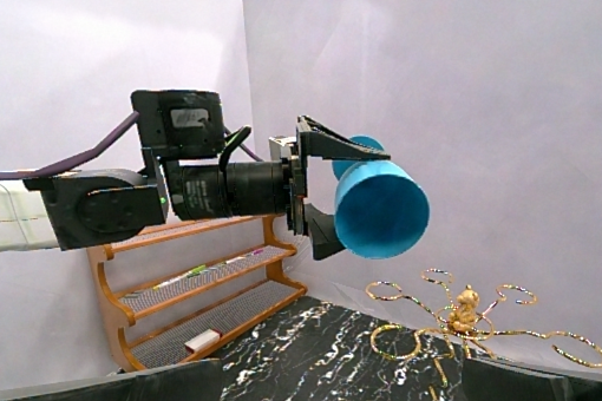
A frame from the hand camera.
From the fingertips, the distance to the blue wine glass at <386, 223> comes to 217 millimeters.
From the fingertips, the distance to pixel <111, 241> comes to 243 millimeters.
From the fingertips, the distance to pixel <174, 202> comes to 237 millimeters.
